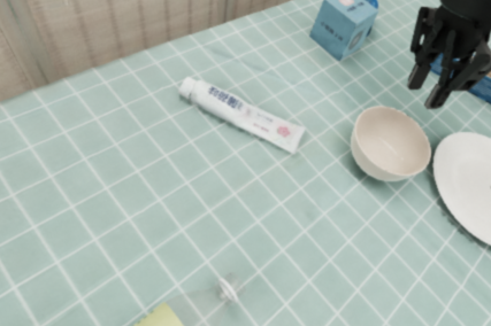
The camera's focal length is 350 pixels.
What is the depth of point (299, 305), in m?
0.402
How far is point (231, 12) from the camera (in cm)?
101.4
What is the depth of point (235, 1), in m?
1.000
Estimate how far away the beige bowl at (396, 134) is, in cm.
51.2
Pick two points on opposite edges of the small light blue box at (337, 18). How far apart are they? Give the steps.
Real size ≈ 10.3 cm
Edges: (321, 5), (363, 40)
Size in pixels = √((363 − 321)² + (40 − 5)²) = 55 px
